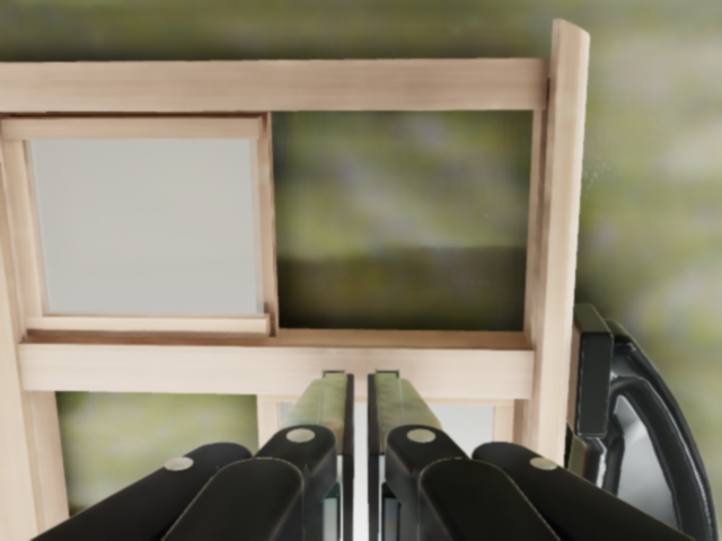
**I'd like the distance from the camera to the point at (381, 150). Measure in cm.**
About 19.0 cm.

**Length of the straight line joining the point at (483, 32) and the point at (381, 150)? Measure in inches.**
approx 1.4 in

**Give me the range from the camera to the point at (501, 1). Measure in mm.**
The camera is 182 mm from the point at (501, 1).

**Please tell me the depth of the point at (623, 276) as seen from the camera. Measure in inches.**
7.8 in, roughly.

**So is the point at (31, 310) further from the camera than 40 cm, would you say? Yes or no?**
no

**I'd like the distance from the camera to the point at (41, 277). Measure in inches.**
Estimated at 7.3 in.

